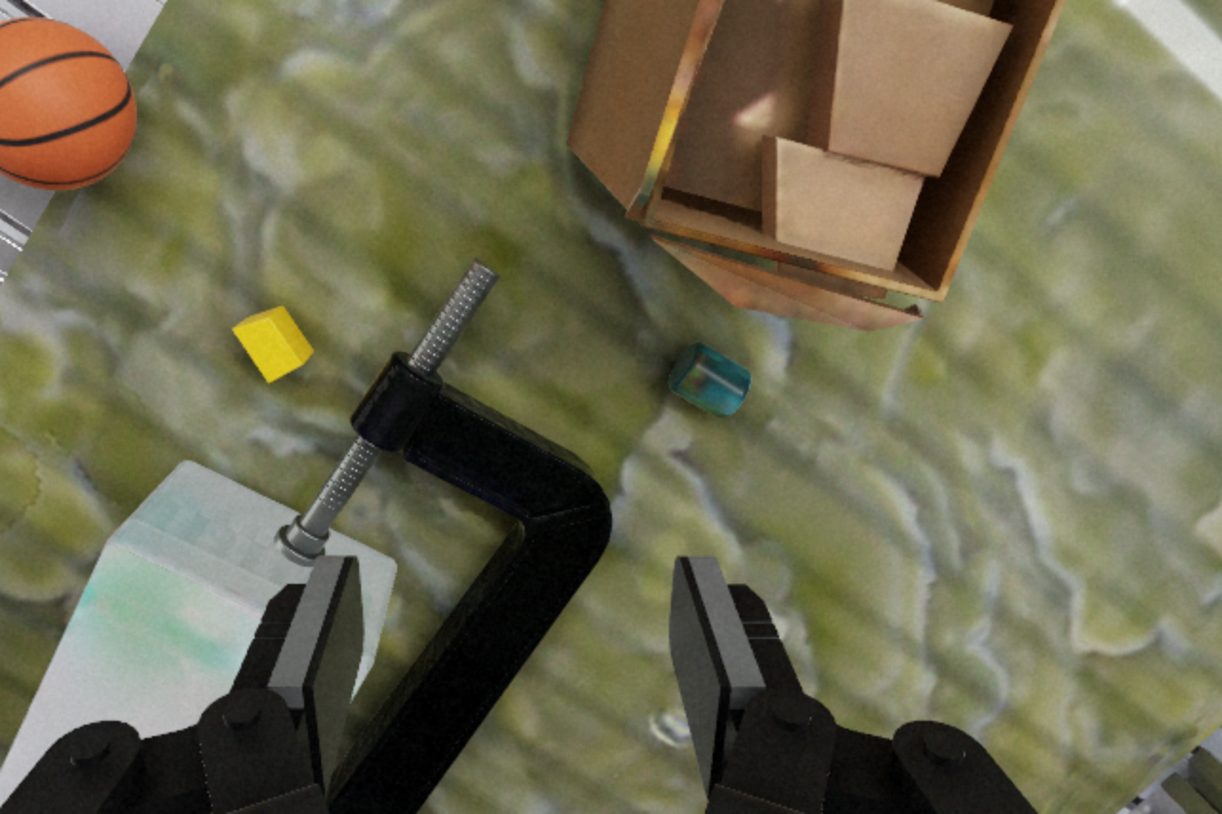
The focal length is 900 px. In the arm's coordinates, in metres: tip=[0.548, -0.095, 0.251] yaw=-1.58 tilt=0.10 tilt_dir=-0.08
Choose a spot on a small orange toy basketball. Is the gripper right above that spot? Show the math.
Small orange toy basketball: at (57, 92)
Going straight down, the gripper lands at: (513, 320)
Offset right in the image ≈ -0.158 m
Offset up in the image ≈ 0.095 m
Image right, in the arm's axes = (cos(yaw), sin(yaw)) = (cos(-1.58), sin(-1.58)) = (-0.009, -1.000)
Image up, in the arm's axes = (-sin(yaw), cos(yaw)) = (1.000, -0.009)
Move = offset right × image right + offset up × image up = -0.158 × (-0.009, -1.000) + 0.095 × (1.000, -0.009) = (0.096, 0.157) m
New position = tip + move = (0.548, -0.095) + (0.096, 0.157) = (0.644, 0.062) m
Distance to move = √(0.096² + 0.157²) = 0.184 m
Lined up (within 0.02 m)? 0.184 ≥ 0.02, so no
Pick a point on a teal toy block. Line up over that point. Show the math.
Teal toy block: at (719, 394)
Going straight down, the gripper lands at: (513, 320)
Offset right in the image ≈ 0.086 m
Offset up in the image ≈ -0.027 m
Image right, in the arm's axes = (cos(yaw), sin(yaw)) = (cos(-1.58), sin(-1.58)) = (-0.009, -1.000)
Image up, in the arm's axes = (-sin(yaw), cos(yaw)) = (1.000, -0.009)
Move = offset right × image right + offset up × image up = 0.086 × (-0.009, -1.000) + (-0.027) × (1.000, -0.009) = (-0.028, -0.086) m
New position = tip + move = (0.548, -0.095) + (-0.028, -0.086) = (0.520, -0.181) m
Distance to move = √((-0.028)² + (-0.086)²) = 0.090 m
Lined up before the move (within 0.02 m)? 0.090 ≥ 0.02, so no
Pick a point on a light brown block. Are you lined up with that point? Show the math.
Light brown block: at (873, 77)
Going straight down, the gripper lands at: (513, 320)
Offset right in the image ≈ 0.100 m
Offset up in the image ≈ 0.096 m
Image right, in the arm's axes = (cos(yaw), sin(yaw)) = (cos(-1.58), sin(-1.58)) = (-0.009, -1.000)
Image up, in the arm's axes = (-sin(yaw), cos(yaw)) = (1.000, -0.009)
Move = offset right × image right + offset up × image up = 0.100 × (-0.009, -1.000) + 0.096 × (1.000, -0.009) = (0.095, -0.101) m
New position = tip + move = (0.548, -0.095) + (0.095, -0.101) = (0.643, -0.196) m
Distance to move = √(0.095² + (-0.101)²) = 0.139 m
Lined up (within 0.02 m)? 0.139 ≥ 0.02, so no
